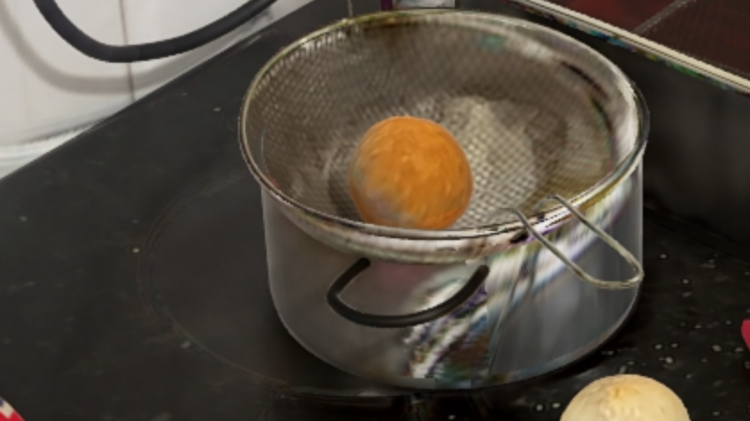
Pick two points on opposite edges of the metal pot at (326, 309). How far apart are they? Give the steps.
Actual span: about 21.1 cm
Edges: (268, 274), (606, 340)
Span in pixels = sqrt((606 - 268)^2 + (340 - 274)^2) = 344 px
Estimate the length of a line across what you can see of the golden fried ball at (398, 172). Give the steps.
Actual span: about 7.6 cm
Edges: (347, 172), (472, 172)
Span in pixels = 472 - 347 = 125 px
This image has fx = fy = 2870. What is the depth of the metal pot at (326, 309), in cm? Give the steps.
Depth = focal length * actual span / span in pixels = 2870 * 21.1 / 344 = 176.0 cm
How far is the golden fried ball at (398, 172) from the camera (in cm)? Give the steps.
Depth = focal length * actual span / span in pixels = 2870 * 7.6 / 125 = 174.5 cm
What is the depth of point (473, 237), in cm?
166.0
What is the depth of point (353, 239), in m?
1.660
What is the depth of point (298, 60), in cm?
181.8
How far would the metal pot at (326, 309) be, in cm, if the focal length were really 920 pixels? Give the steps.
Depth = focal length * actual span / span in pixels = 920 * 21.1 / 344 = 56.4 cm
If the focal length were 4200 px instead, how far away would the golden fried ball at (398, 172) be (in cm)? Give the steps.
Depth = focal length * actual span / span in pixels = 4200 * 7.6 / 125 = 255.4 cm
